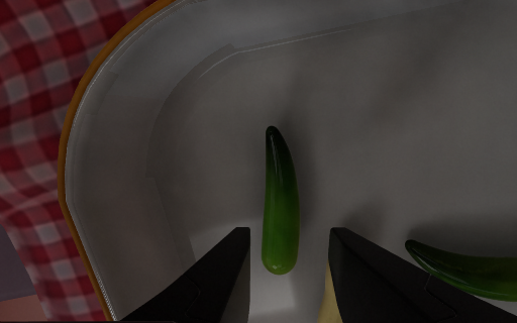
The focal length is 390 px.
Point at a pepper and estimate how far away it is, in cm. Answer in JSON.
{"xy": [277, 164], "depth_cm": 11.6}
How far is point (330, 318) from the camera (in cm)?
13.5
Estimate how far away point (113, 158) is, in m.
0.11
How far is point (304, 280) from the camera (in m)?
0.14
